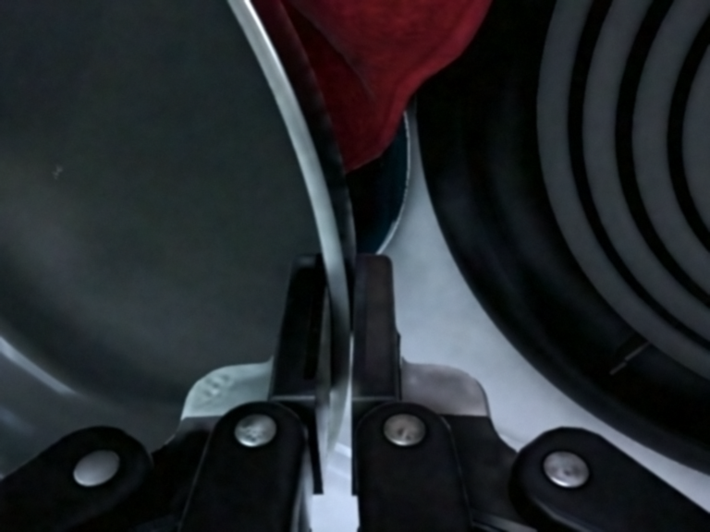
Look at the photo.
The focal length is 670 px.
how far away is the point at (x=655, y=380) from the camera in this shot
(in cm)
23 cm

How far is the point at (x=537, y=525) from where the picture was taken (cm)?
7 cm

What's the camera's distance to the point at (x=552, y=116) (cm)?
18 cm

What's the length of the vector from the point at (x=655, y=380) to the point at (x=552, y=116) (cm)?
11 cm

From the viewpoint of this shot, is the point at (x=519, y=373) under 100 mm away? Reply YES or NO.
NO

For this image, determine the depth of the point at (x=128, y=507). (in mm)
74 mm

